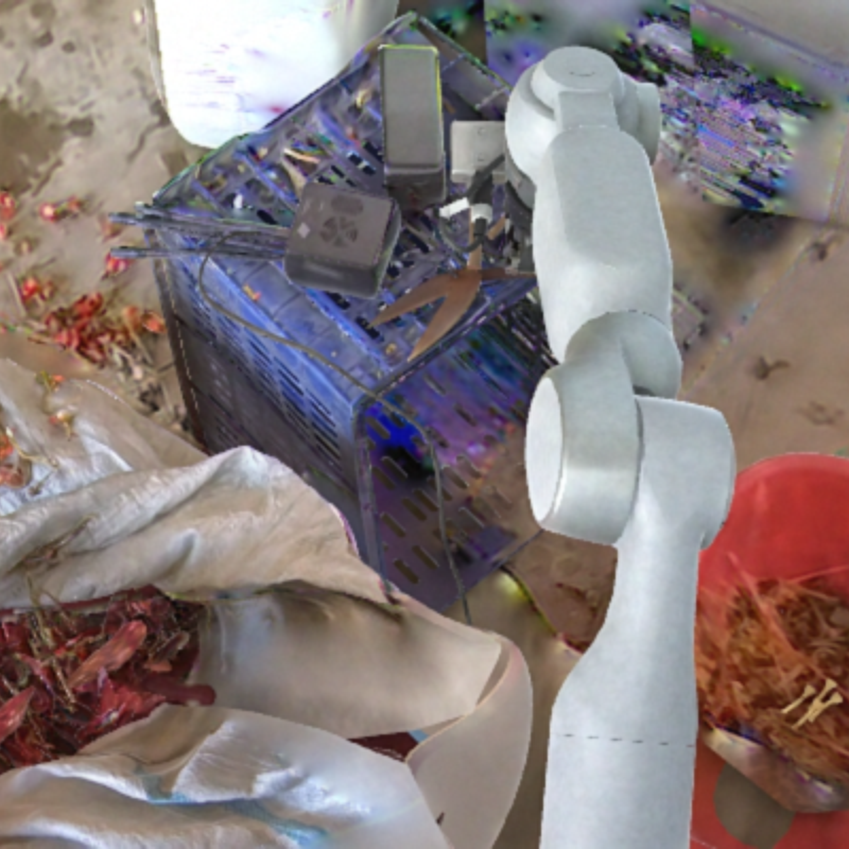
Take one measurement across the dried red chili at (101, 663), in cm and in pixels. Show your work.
Actual span ≈ 6.9 cm
Endpoints: (78, 685), (144, 624)
Span in pixels = √((144 − 78)² + (685 − 624)²) = 90 px
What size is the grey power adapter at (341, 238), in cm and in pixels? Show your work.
Actual span ≈ 8.6 cm
Endpoints: (330, 292), (353, 189)
Span in pixels = √((353 − 330)² + (292 − 189)²) = 106 px
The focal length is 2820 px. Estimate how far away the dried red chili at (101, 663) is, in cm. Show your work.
Depth = focal length × actual span ÷ span in pixels = 2820 × 6.9 ÷ 90 = 216.2 cm
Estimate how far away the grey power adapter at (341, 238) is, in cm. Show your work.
Depth = focal length × actual span ÷ span in pixels = 2820 × 8.6 ÷ 106 = 228.8 cm
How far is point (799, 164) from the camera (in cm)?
279.4
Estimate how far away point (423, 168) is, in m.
2.301
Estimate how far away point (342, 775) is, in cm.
210.3
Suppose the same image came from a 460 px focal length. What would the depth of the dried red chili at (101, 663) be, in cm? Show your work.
Depth = focal length × actual span ÷ span in pixels = 460 × 6.9 ÷ 90 = 35.3 cm
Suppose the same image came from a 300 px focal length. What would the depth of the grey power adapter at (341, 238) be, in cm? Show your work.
Depth = focal length × actual span ÷ span in pixels = 300 × 8.6 ÷ 106 = 24.3 cm
